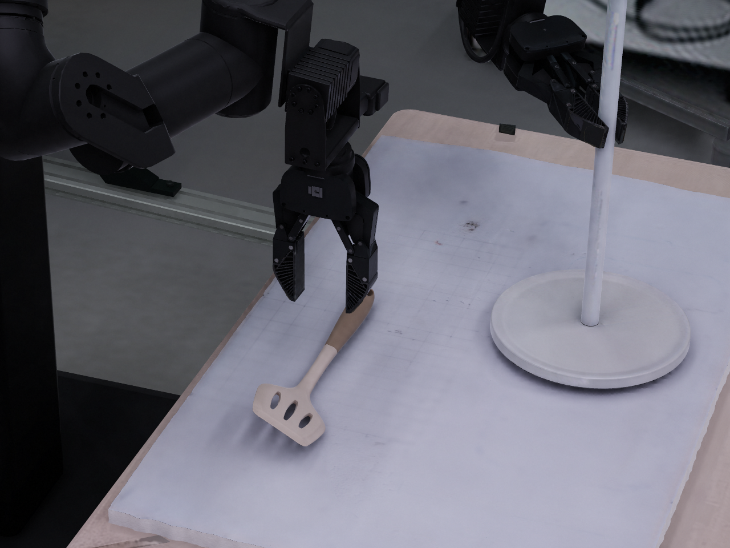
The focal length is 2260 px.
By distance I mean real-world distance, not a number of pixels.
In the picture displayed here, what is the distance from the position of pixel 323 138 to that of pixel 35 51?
31.8cm

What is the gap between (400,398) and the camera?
2.301 meters

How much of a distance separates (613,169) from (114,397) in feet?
2.358

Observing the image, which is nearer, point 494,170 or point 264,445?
point 264,445

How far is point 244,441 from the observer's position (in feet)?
7.338

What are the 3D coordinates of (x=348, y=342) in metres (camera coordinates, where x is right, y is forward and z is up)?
(-0.018, 2.387, -0.072)

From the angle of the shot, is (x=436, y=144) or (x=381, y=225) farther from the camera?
(x=436, y=144)

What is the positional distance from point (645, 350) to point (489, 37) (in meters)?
0.377

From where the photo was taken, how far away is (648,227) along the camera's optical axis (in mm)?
2595

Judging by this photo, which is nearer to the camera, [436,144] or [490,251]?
[490,251]

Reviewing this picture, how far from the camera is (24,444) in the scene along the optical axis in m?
2.668

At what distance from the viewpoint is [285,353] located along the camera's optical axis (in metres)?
2.369

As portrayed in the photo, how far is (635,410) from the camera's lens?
228.9 centimetres

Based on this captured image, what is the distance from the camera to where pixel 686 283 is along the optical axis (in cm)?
249.5

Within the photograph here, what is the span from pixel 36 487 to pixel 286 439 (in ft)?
1.931

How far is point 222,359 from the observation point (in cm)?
235.6

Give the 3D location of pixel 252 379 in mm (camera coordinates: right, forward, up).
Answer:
(-116, 2327, -108)
